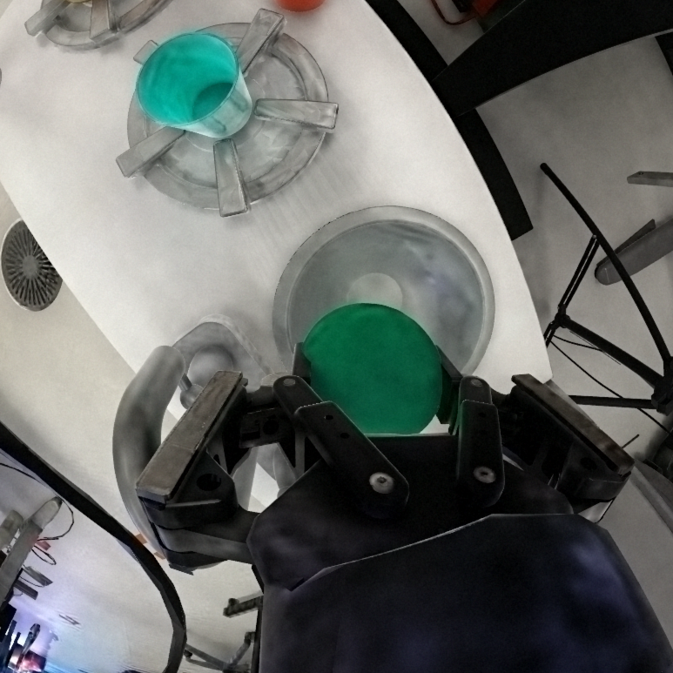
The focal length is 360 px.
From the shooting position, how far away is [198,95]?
174 mm

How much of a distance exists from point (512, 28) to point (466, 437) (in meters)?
0.439

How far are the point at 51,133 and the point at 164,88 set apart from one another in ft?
0.437

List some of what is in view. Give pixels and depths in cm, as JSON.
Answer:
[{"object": "teal cup", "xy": [200, 90], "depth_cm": 17.2}]

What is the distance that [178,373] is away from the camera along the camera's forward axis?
14.8 centimetres

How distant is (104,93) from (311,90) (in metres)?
0.148

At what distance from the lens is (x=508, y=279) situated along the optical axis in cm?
24.6

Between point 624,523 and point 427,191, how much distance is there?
0.247m

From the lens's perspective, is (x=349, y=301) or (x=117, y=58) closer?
(x=117, y=58)

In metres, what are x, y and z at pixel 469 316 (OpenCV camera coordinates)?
(0.106, -0.017, 0.271)

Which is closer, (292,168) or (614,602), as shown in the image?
(614,602)

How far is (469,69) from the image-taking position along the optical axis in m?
0.390

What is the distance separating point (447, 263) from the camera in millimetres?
266

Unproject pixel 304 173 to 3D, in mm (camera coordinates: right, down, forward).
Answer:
(-19, -105, 212)

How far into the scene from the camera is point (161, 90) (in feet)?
0.450

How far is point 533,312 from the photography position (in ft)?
0.842

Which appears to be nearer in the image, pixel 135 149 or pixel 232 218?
pixel 135 149

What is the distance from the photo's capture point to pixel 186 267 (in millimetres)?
229
